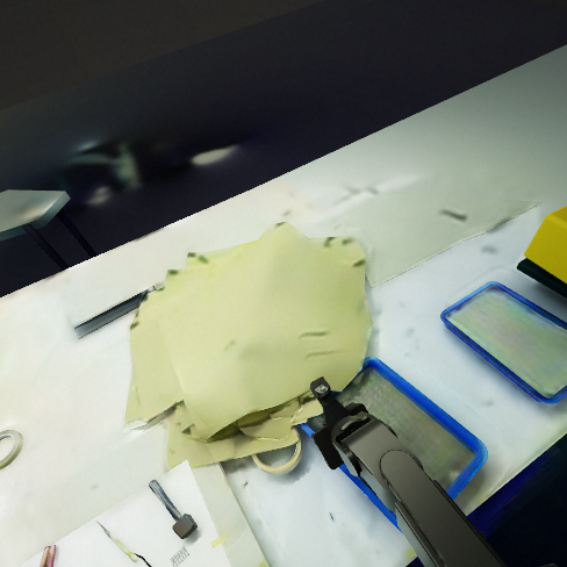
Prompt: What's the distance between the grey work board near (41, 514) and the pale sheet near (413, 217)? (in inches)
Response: 45.2 in or so.

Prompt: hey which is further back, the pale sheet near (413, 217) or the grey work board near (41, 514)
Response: I'd go with the pale sheet.

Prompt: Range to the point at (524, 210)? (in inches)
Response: About 38.5 in from the camera.

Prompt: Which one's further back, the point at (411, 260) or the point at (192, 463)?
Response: The point at (411, 260) is farther.

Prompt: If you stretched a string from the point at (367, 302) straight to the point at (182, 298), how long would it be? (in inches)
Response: About 18.8 in apart.

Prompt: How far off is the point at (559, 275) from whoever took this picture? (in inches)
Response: About 27.7 in.

